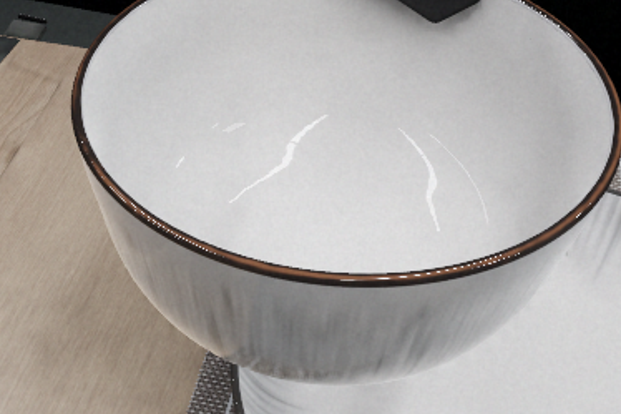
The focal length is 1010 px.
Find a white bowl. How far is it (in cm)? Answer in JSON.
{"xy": [450, 162], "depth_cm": 26.4}
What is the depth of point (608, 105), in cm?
21.0
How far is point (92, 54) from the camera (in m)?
0.23
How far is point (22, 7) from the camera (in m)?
1.81
